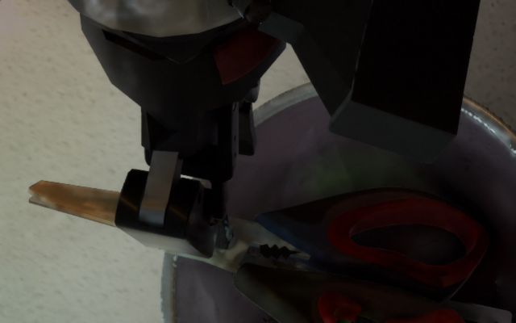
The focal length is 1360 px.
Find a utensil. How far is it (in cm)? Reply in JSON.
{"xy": [297, 229], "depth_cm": 64.7}
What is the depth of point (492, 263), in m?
0.670
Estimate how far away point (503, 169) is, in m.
0.639
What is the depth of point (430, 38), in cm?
42.0
